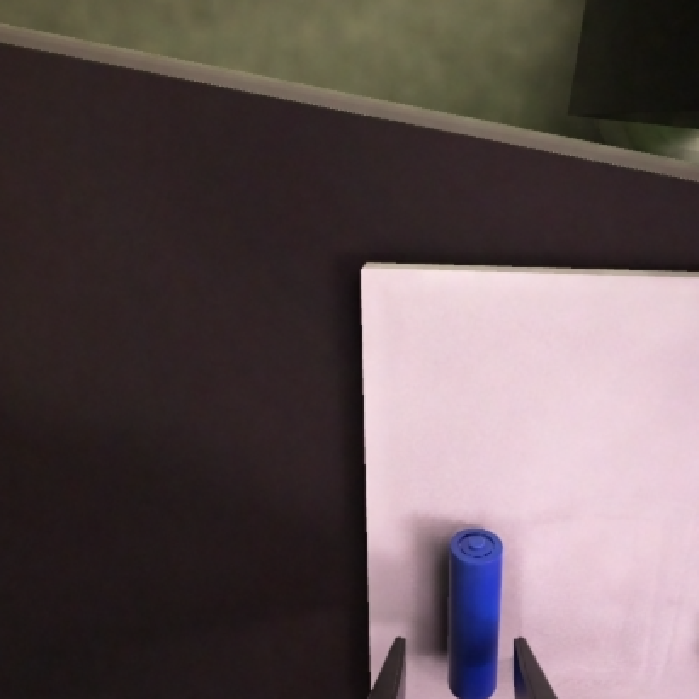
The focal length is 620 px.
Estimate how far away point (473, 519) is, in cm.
17.0
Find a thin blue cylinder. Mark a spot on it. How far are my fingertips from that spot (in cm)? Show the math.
Where the fingertips would meet: at (459, 657), depth ≈ 16.6 cm
Thin blue cylinder: at (471, 681), depth ≈ 17.2 cm
Forward = object depth − fingertip depth = 17.2 − 16.6 = 0.6 cm
Right of the fingertips ≈ 0.4 cm
Down from the fingertips ≈ 1.0 cm
Distance = √(forward² + right² + down²) = √(0.6² + 0.4² + 1.0²) = 1.2 cm
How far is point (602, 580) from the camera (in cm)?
17.6
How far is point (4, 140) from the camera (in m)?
0.143
